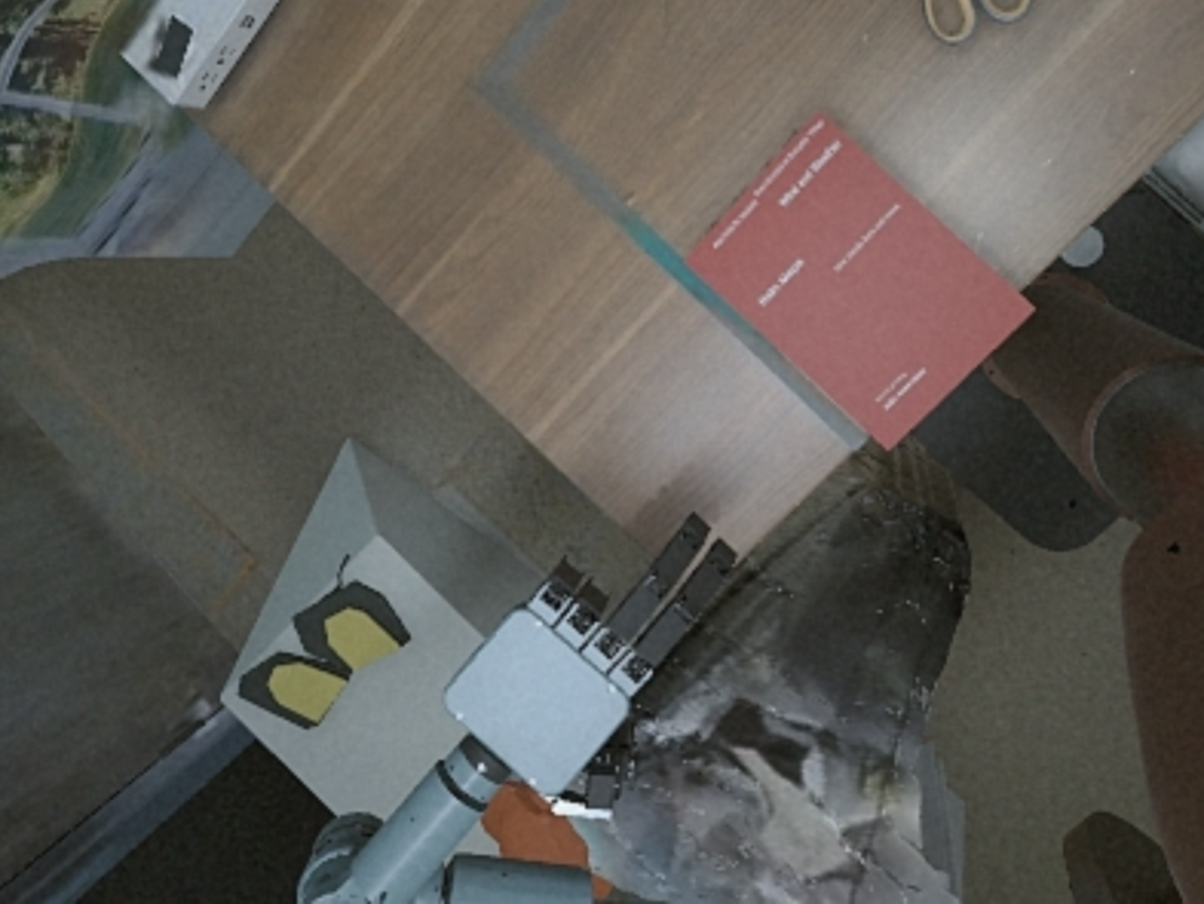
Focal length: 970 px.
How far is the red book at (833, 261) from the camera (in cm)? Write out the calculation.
True size ≈ 23.7 cm
Endpoints: (750, 186), (962, 379)
Size in the image = sqrt((962 - 750)^2 + (379 - 186)^2) = 287 px
Depth = focal length * true size / size in the image = 970 * 23.7 / 287 = 80.1 cm
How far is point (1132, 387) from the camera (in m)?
0.815
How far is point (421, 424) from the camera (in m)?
1.895
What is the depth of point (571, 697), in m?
0.672
